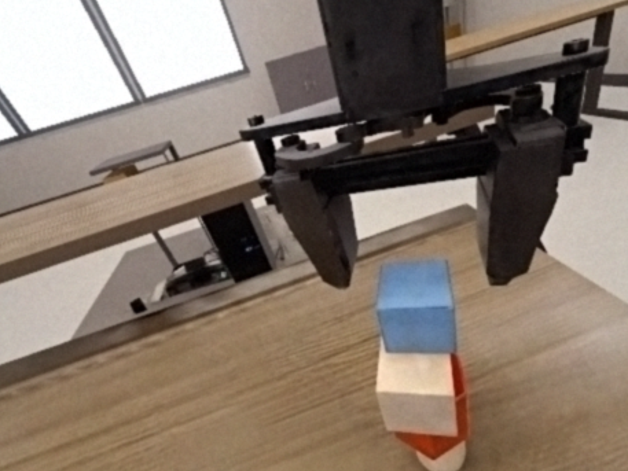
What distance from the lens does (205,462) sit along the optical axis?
0.221m

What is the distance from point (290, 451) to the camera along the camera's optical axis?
0.688ft

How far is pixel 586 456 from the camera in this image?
0.160 meters

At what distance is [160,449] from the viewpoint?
239 millimetres

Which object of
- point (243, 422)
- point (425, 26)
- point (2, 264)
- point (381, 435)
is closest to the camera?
point (425, 26)

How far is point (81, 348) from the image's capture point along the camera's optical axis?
37.1 cm

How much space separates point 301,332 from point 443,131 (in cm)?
23.2

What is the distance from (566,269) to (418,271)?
22.2 centimetres

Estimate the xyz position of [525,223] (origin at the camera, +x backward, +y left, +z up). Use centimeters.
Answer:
(-9.1, -6.3, 0.4)

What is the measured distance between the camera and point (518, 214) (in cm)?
9.0

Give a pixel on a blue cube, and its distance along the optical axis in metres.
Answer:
[429,300], 0.119 metres

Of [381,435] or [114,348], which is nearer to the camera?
[381,435]

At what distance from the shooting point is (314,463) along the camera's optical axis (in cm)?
19.9

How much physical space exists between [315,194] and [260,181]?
0.96 inches

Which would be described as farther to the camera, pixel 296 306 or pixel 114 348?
pixel 114 348

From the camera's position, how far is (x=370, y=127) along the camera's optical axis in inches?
3.73

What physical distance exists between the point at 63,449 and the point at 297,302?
21.9cm

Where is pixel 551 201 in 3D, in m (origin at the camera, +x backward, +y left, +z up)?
(-0.085, -0.067, 0.010)
